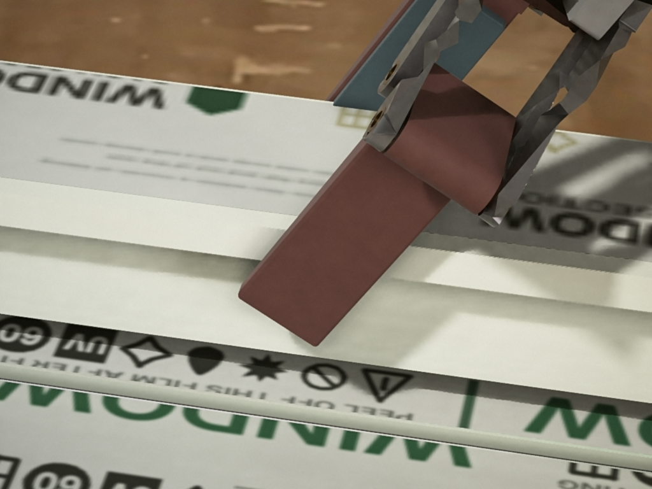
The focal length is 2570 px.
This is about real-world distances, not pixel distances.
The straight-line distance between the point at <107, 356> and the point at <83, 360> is 0.6 centimetres.
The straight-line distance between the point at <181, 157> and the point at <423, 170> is 8.9 centimetres.
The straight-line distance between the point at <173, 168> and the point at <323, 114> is 4.1 centimetres.
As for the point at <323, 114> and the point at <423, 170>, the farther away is the point at <323, 114>.
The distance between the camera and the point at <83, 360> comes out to 59.0 centimetres.
